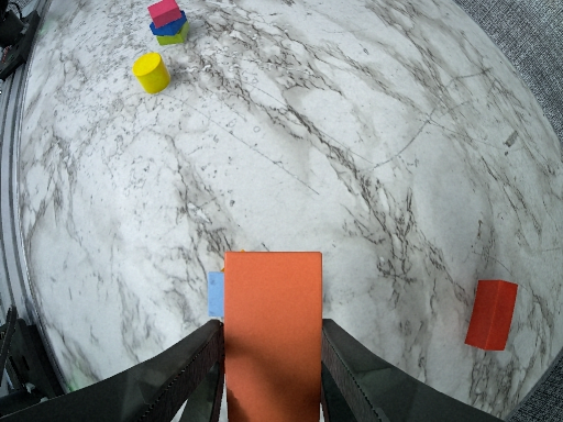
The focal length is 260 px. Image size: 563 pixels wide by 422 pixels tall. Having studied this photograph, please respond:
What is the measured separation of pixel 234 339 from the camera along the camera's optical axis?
70mm

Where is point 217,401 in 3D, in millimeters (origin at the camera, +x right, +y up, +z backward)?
(-19, -56, -61)

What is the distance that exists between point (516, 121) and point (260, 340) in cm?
38.2

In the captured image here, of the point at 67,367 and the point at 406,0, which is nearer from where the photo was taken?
the point at 67,367

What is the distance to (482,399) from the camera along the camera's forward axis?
16.1 centimetres

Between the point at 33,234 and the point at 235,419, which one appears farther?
the point at 33,234

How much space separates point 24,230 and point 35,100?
0.598 feet

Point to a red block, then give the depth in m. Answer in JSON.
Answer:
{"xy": [495, 323], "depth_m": 0.150}

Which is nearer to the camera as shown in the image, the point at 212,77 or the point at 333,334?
the point at 333,334

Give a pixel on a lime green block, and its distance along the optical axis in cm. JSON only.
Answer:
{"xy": [162, 39], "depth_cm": 22.3}

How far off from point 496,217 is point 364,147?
0.514 feet

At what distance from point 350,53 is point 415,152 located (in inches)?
4.90

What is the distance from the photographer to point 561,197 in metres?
0.210

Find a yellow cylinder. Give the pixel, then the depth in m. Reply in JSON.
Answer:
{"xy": [158, 74], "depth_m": 0.198}

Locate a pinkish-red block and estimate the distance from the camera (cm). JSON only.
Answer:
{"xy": [164, 7], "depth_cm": 19.1}

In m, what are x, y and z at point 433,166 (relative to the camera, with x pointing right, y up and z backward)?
(0.139, 0.041, -0.209)

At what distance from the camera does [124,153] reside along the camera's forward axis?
20.4cm

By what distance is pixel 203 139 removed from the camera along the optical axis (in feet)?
0.683

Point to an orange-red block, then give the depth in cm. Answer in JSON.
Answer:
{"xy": [271, 339], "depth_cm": 7.0}

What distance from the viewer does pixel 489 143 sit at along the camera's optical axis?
219 millimetres

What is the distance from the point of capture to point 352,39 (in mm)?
240

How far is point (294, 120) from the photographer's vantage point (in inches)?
8.41
